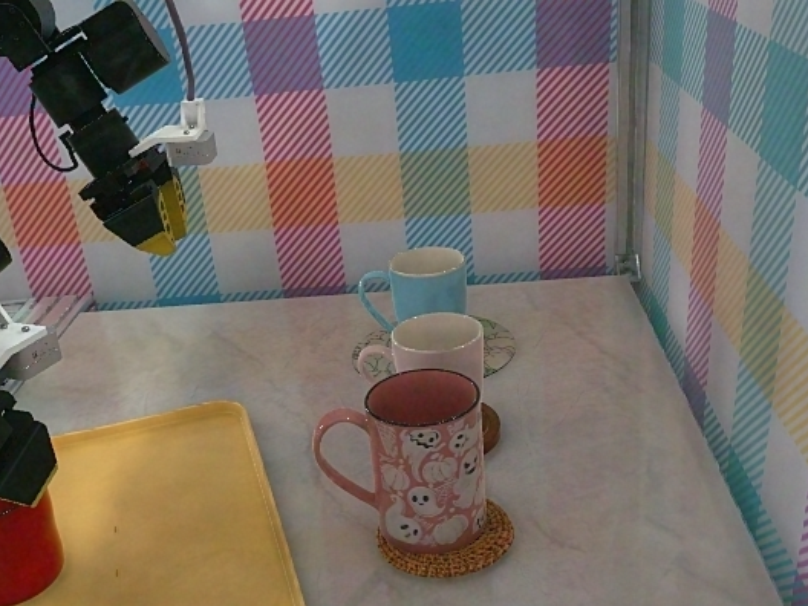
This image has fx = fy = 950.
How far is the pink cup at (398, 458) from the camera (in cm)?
74.4
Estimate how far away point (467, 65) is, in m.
1.15
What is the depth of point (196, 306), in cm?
124.1
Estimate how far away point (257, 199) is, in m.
1.25
